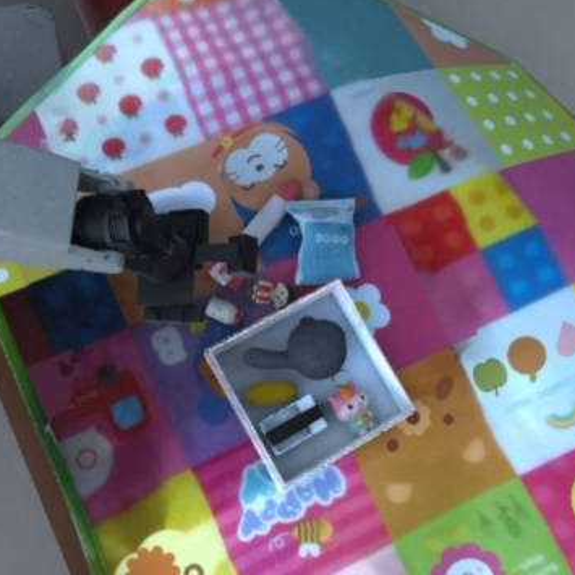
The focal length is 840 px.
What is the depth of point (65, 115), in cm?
114.4
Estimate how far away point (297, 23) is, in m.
1.236
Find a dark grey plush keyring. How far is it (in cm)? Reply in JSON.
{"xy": [306, 350], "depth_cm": 105.0}
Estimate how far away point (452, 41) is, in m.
1.406
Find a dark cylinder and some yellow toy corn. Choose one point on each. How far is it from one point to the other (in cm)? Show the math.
Dark cylinder: pixel (282, 430), depth ≈ 105.1 cm
Yellow toy corn: pixel (281, 389), depth ≈ 107.3 cm
Gap across the image ≈ 4.8 cm
Depth gap = 107.3 − 105.1 = 2.2 cm
Straight-line distance = √(gap across the image² + depth gap²) = √(4.8² + 2.2²) = 5.3 cm
